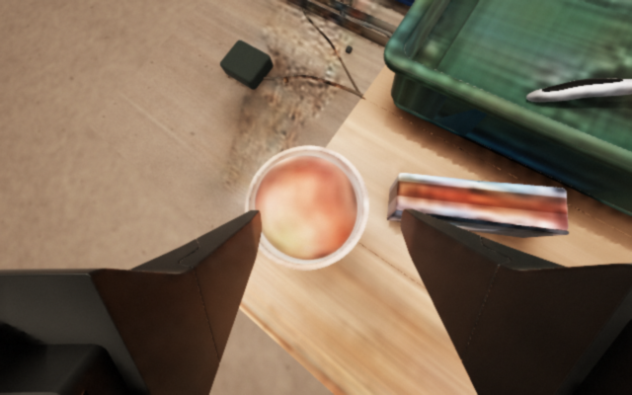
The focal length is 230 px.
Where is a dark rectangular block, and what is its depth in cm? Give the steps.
Position in the image: (244, 60)
Edges: (228, 53), (266, 75)
Apparent span = √((266 − 228)² + (75 − 53)²) = 44 px
Physical span ≈ 16.3 cm
Depth = focal length × physical span / apparent span = 230 × 16.3 / 44 = 85.2 cm
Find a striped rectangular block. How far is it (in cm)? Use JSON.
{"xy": [535, 217], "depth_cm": 19.6}
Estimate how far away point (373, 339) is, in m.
0.240
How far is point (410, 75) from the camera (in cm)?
21.3
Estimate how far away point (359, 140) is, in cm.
28.9
